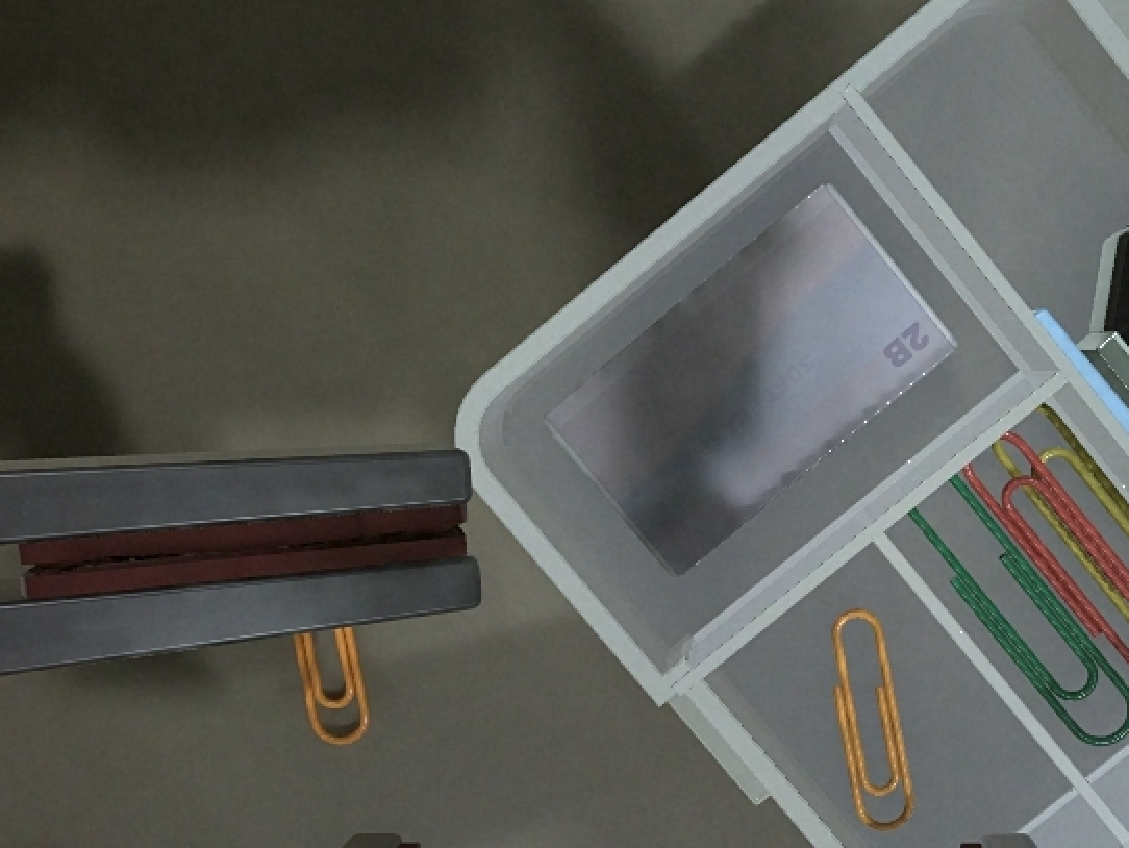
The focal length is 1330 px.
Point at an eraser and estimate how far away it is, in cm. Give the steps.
Location: (788, 311)
Edge pixels: (606, 498), (894, 262)
Span in the image = sqrt((894 - 606)**2 + (498 - 262)**2) = 372 px
Real span ~ 5.0 cm
Depth = focal length * real span / span in the image = 1330 * 5.0 / 372 = 17.9 cm
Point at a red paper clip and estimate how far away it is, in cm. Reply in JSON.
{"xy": [1080, 609], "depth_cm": 18.9}
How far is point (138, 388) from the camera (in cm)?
18.8
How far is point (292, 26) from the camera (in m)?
0.184
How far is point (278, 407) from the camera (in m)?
0.189
